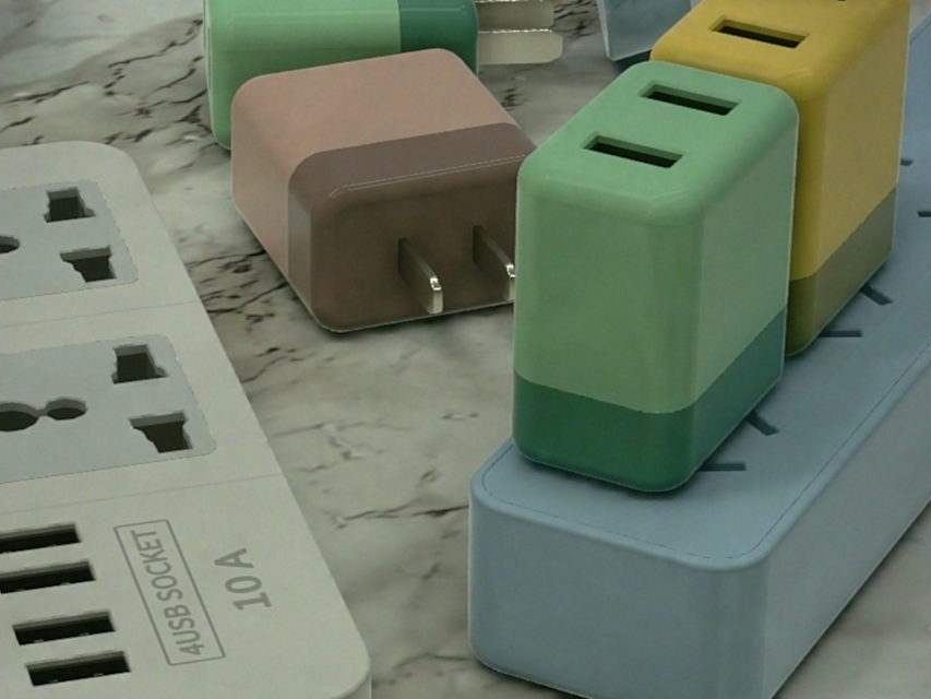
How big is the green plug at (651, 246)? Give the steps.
True size: about 6.0 cm
Opposite edges: (636, 489), (663, 61)
Apparent size = sqrt((663 - 636)^2 + (489 - 61)^2) = 429 px
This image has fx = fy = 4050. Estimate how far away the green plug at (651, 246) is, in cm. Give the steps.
Depth = focal length * true size / apparent size = 4050 * 6.0 / 429 = 56.6 cm
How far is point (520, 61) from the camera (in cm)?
71.0
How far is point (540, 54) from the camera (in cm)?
70.9
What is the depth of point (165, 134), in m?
0.709
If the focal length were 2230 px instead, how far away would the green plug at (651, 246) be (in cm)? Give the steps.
Depth = focal length * true size / apparent size = 2230 * 6.0 / 429 = 31.2 cm
